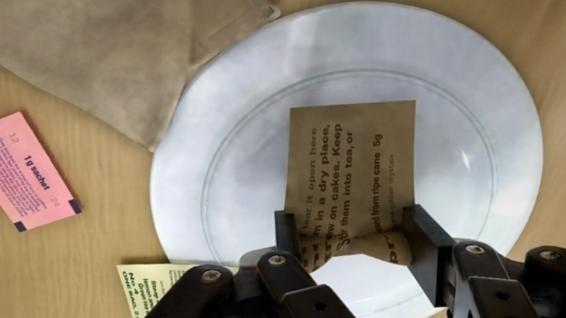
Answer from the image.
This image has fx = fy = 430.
Input: Depth-wise, the tan packet at (338, 143) or the pink packet at (0, 168): which comes first?
Output: tan packet
Input: If I'm looking through this camera, how far away is the surface at (100, 226)? Give it in inches. Number only.
Output: 8.3
Input: From the camera's point of view, which is nearer: the surface at (455, 230) or the surface at (337, 83)?
Output: surface at (337, 83)
Input: Identify the one closer to the camera: the surface at (226, 222) or the surface at (327, 234).
Output: surface at (327, 234)
Input: If I'm looking through this camera, how far away is the surface at (504, 11)? Give it in inches. Number only.
Output: 6.9
